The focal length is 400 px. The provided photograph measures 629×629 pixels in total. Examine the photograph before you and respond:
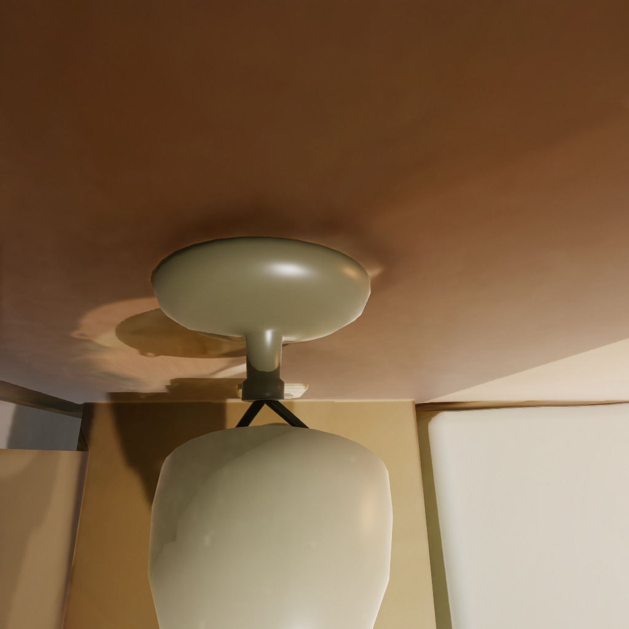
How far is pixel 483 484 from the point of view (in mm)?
621

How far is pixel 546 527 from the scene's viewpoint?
0.612 meters

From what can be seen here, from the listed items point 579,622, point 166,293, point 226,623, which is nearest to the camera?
point 226,623

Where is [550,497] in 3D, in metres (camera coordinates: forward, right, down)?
(0.629, 0.371, 0.288)

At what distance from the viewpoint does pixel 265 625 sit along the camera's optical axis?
0.129 metres

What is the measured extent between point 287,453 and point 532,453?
63.8 cm

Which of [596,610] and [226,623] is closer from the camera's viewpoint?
[226,623]

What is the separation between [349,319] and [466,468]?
533 mm

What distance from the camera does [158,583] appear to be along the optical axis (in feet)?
0.484

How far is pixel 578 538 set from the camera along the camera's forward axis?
61.4cm

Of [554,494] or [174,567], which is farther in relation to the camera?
[554,494]

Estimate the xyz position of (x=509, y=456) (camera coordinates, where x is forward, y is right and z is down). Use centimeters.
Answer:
(64.2, 31.3, 22.7)

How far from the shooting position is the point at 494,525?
60.3 centimetres

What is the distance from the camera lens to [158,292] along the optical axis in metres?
0.179

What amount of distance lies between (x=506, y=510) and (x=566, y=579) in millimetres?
122

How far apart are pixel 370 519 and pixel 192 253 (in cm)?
12.6

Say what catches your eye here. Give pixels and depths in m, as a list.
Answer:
- wall lamp mount (301, 301): 0.171 m
- white wall lamp shade (234, 523): 0.140 m

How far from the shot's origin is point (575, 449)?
662 mm
